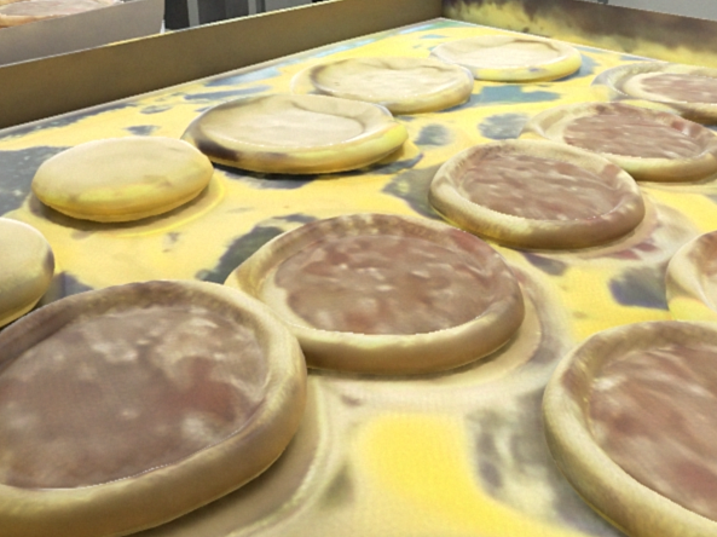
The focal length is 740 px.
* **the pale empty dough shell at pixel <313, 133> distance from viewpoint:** 39.0 centimeters
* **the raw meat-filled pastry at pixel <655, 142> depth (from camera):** 37.8 centimeters
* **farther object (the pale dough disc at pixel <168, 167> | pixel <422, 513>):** The pale dough disc at pixel <168, 167>
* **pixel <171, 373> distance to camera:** 20.9 centimeters
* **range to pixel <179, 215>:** 31.9 centimeters
